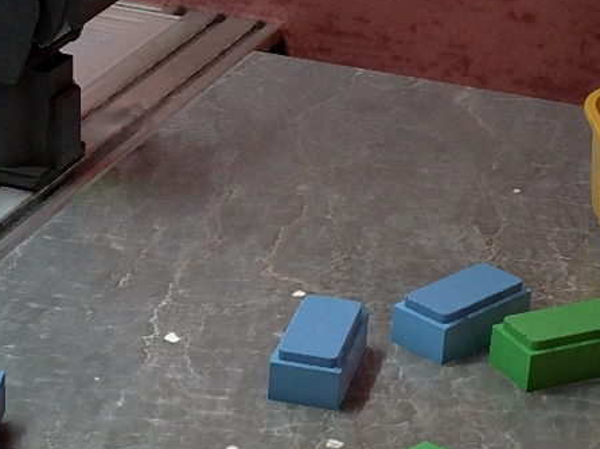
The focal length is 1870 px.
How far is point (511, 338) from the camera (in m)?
0.845
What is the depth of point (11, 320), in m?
0.877
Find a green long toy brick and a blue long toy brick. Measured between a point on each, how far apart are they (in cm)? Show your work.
Green long toy brick: at (595, 336), depth ~ 84.7 cm
Blue long toy brick: at (427, 313), depth ~ 85.9 cm
Offset in the image plane ~ 7.6 cm
Depth offset = 85.9 - 84.7 = 1.2 cm
Total distance = sqrt(offset in the image plane**2 + depth offset**2) = sqrt(7.6**2 + 1.2**2) = 7.7 cm
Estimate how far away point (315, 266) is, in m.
0.946
